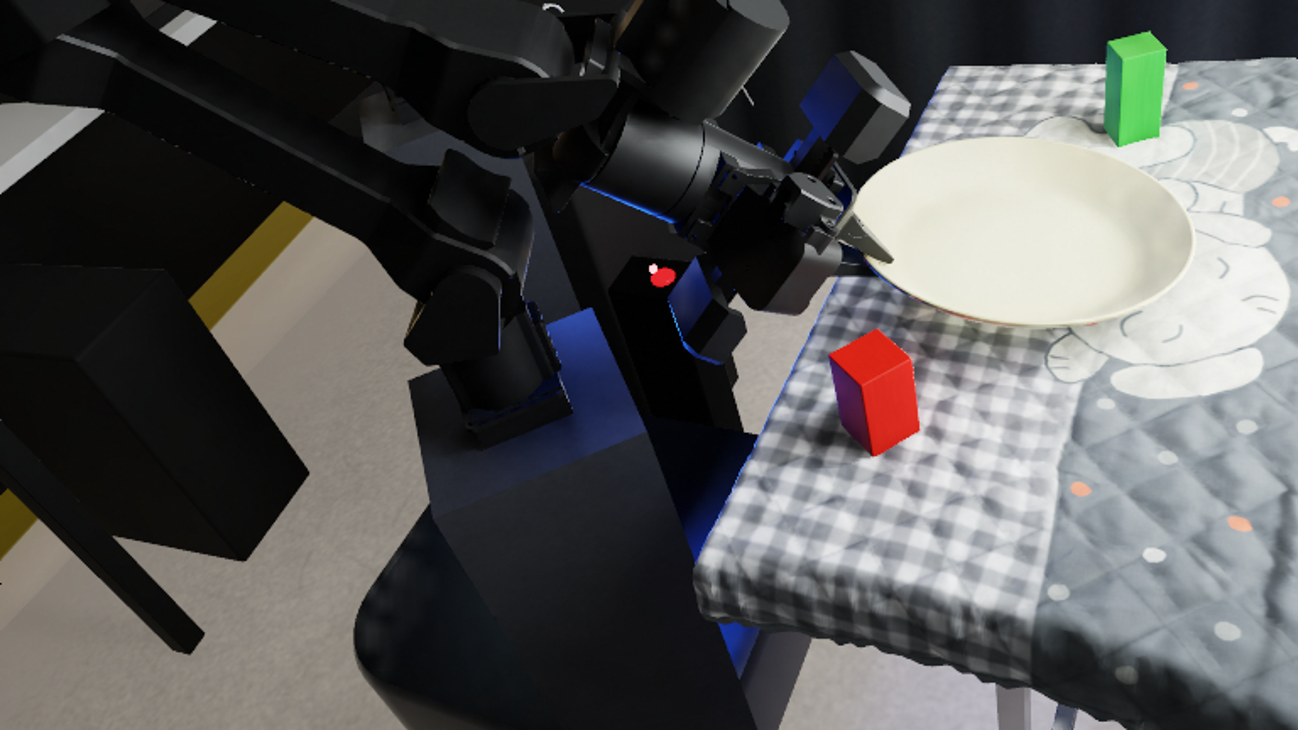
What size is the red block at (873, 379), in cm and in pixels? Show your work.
Physical size ≈ 6.5 cm
Opposite edges: (865, 334), (887, 449)
Size in the image = sqrt((887 - 865)^2 + (449 - 334)^2) = 117 px
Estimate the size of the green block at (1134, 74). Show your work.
Physical size ≈ 7.3 cm
Opposite edges: (1132, 143), (1136, 34)
Size in the image = sqrt((1136 - 1132)^2 + (143 - 34)^2) = 109 px
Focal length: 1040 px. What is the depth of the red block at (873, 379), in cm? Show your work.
Distance from the camera = focal length * physical size / size in the image = 1040 * 6.5 / 117 = 57.8 cm
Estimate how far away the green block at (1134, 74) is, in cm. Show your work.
Distance from the camera = focal length * physical size / size in the image = 1040 * 7.3 / 109 = 69.7 cm
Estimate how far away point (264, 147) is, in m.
0.538
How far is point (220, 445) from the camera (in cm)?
165.7
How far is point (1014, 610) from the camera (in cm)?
48.6
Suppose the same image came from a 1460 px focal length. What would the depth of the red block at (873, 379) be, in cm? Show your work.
Distance from the camera = focal length * physical size / size in the image = 1460 * 6.5 / 117 = 81.1 cm
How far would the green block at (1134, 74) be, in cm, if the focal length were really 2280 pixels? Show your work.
Distance from the camera = focal length * physical size / size in the image = 2280 * 7.3 / 109 = 152.7 cm
